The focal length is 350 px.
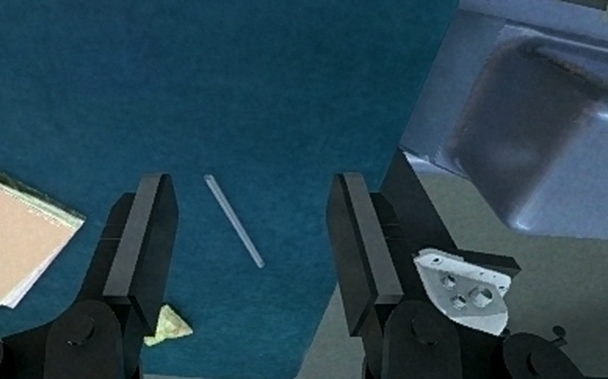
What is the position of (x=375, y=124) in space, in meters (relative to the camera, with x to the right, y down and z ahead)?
(0.072, -0.076, 0.406)

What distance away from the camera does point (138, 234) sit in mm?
78

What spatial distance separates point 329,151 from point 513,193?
249mm

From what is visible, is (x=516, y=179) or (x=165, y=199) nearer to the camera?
(x=165, y=199)

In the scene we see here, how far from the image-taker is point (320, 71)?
0.35 m

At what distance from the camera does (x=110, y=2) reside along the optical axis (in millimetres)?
283

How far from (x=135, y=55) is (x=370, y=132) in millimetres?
265

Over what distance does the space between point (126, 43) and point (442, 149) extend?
52.3 centimetres

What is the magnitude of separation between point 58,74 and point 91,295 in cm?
35.4

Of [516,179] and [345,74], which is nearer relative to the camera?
[345,74]

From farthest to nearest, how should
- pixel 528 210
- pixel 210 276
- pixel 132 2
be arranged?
pixel 210 276
pixel 528 210
pixel 132 2

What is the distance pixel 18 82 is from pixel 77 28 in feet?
0.32

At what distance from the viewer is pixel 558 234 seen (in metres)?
0.52

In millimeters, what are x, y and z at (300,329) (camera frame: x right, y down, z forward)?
(-21, 257, 692)

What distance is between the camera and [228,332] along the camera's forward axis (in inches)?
26.88

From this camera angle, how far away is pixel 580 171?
44.4 cm

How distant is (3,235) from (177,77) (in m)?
0.35

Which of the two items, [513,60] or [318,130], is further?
[513,60]

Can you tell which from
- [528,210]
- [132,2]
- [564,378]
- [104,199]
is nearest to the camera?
[564,378]

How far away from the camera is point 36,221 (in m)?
0.42

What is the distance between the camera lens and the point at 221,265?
54.7 centimetres

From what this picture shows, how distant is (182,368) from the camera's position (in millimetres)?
771

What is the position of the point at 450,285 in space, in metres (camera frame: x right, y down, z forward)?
(0.187, 0.125, 0.530)
